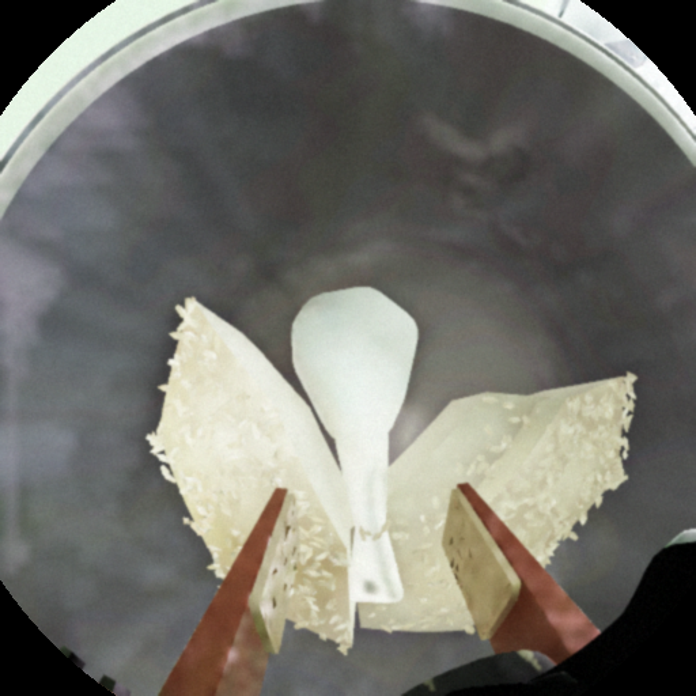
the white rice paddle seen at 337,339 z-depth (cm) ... 14
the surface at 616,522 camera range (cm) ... 8
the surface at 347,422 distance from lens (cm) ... 13
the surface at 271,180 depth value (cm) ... 9
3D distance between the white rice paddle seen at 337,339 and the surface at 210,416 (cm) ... 7
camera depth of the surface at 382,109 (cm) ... 7
